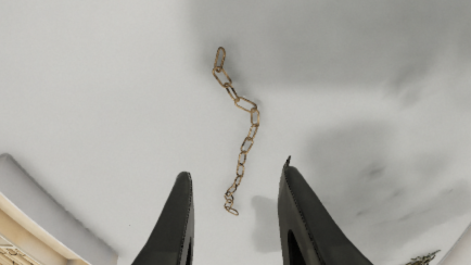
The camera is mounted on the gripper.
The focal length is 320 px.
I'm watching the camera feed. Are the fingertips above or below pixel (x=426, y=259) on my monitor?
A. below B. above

B

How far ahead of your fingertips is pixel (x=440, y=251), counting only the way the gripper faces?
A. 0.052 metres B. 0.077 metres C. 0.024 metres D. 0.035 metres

A

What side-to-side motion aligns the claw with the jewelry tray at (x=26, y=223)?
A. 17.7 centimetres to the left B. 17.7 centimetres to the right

A

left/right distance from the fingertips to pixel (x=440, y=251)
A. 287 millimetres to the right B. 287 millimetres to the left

A

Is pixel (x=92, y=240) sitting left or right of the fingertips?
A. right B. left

B

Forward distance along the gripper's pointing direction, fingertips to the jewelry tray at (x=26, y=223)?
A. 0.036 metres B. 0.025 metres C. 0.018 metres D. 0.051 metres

D

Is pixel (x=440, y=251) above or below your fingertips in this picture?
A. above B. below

B

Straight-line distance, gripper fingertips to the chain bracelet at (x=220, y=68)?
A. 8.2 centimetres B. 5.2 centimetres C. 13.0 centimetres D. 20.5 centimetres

B

